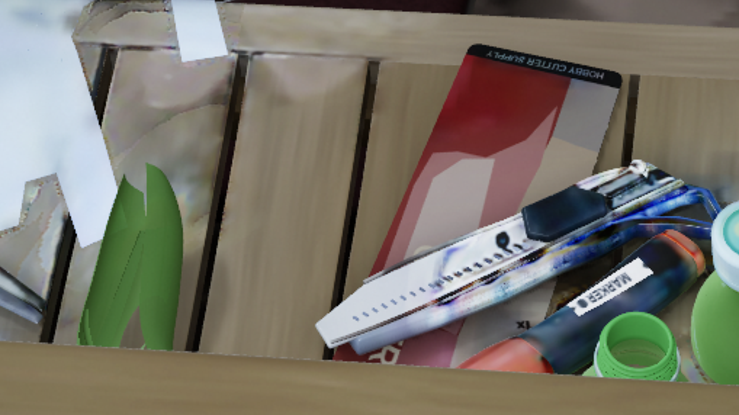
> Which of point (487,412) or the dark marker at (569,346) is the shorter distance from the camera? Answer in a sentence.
The nearer to the camera, of point (487,412) and the dark marker at (569,346), is point (487,412).
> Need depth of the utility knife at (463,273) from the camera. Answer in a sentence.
The range from the camera to the utility knife at (463,273) is 1.33 metres.
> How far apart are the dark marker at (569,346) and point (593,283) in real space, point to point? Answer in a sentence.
As the crow flies, the dark marker at (569,346) to point (593,283) is 0.04 metres.
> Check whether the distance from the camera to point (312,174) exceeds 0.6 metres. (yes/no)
Yes.
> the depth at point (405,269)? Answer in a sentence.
Point (405,269) has a depth from the camera of 1.34 metres.
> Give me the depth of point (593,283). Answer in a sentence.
Along the camera's viewing axis, point (593,283) is 1.34 metres out.
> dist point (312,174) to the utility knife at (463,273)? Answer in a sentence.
In the real scene, point (312,174) and the utility knife at (463,273) are separated by 0.08 metres, point to point.
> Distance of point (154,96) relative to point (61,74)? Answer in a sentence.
The Euclidean distance from point (61,74) to point (154,96) measures 0.04 metres.
